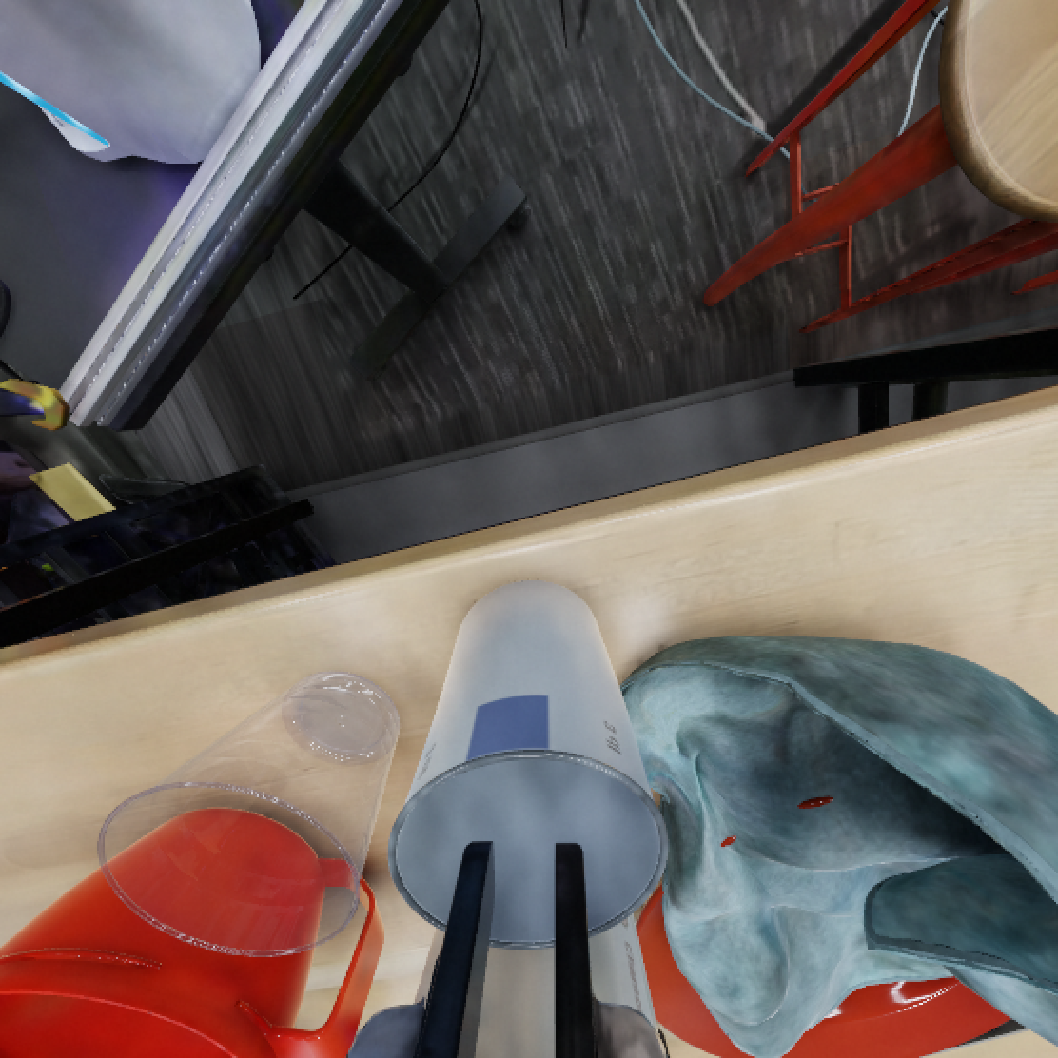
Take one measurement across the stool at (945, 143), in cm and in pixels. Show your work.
Actual size ≈ 33.4 cm
Endpoints: (895, 13), (990, 258)
Apparent size = sqrt((990 - 895)^2 + (258 - 13)^2) = 263 px
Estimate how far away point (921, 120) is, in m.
0.42
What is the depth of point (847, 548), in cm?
17.3
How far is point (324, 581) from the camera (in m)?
0.19
